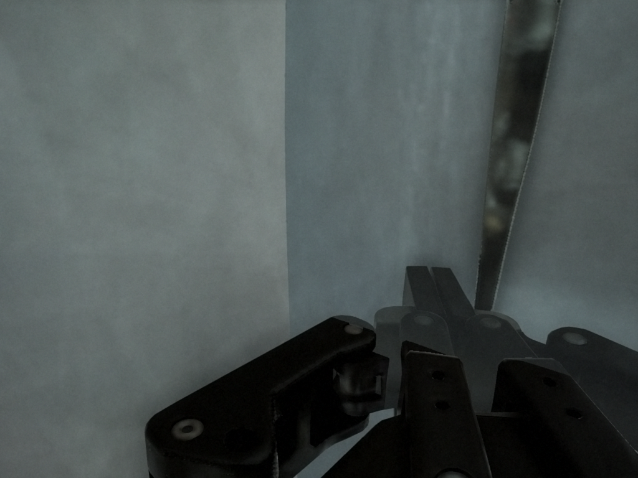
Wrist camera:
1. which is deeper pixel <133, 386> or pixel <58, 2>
Pixel <133, 386>.
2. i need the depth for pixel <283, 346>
~11.0 cm.
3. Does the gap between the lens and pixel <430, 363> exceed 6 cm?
Yes.
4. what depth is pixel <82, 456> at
~8.9 cm.
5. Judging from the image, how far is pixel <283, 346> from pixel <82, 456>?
~4.4 cm.
